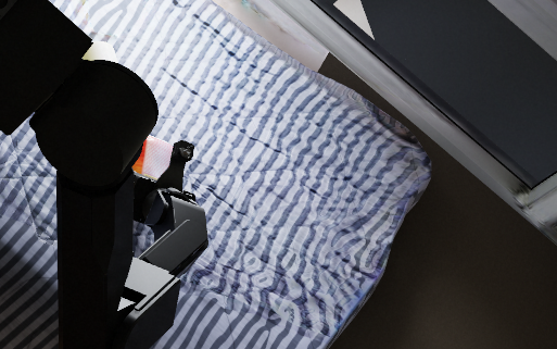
- Report the depth value at the spot at pixel (35, 75). Reply in plain English.
- The range from the camera to the spot at pixel (35, 75) is 8.2 feet.
- farther from camera: the spot at pixel (290, 61) than the spot at pixel (0, 28)? Reply YES or NO.
- YES
- Estimate the distance from the camera to the spot at pixel (144, 284). Reply in plain English.
- As far as I can tell, the spot at pixel (144, 284) is 9.4 feet from the camera.
- Checking: how far is the spot at pixel (144, 284) from the spot at pixel (381, 175)? Reply in plain English.
- Going straight from the spot at pixel (144, 284) to the spot at pixel (381, 175) covers 2.6 feet.
- How far back from the lens is the spot at pixel (152, 69)? Reply in plain English.
- From the lens, the spot at pixel (152, 69) is about 11.3 feet away.
- Estimate the distance from the camera to the spot at pixel (375, 215). Reply in plain English.
- The depth at the spot at pixel (375, 215) is 11.6 feet.
- Need depth of the spot at pixel (381, 175) from the camera. Reply in plain English.
- From the viewpoint of this photo, the spot at pixel (381, 175) is 11.7 feet away.
